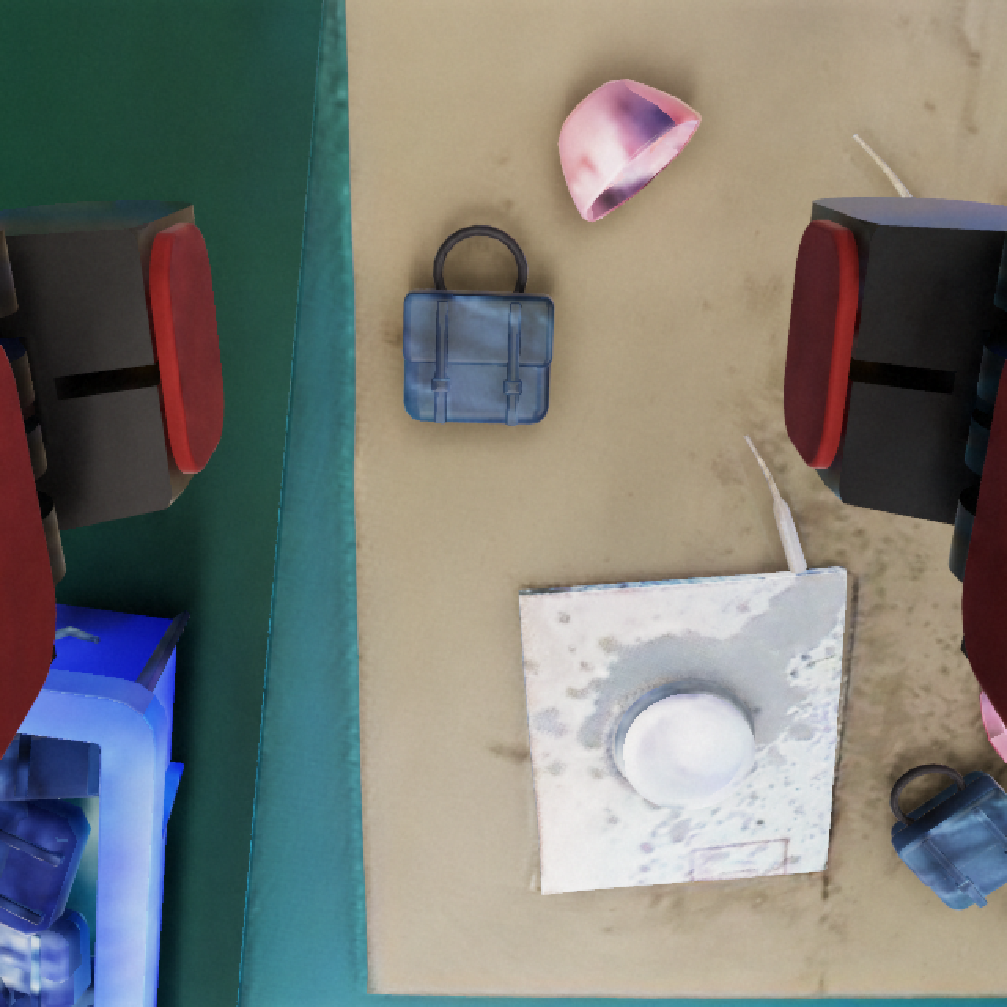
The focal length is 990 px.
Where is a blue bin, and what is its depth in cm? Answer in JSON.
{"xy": [132, 677], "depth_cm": 31.0}
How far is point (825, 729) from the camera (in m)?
0.334
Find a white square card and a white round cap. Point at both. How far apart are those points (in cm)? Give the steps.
White square card: at (647, 641), depth ≈ 32.1 cm
White round cap: at (705, 738), depth ≈ 32.3 cm
Offset in the image plane ≈ 3.8 cm
Depth offset = 32.3 − 32.1 = 0.2 cm
Total distance = √(offset in the image plane² + depth offset²) = √(3.8² + 0.2²) = 3.8 cm
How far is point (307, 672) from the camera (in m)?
0.331
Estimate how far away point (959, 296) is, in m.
0.122
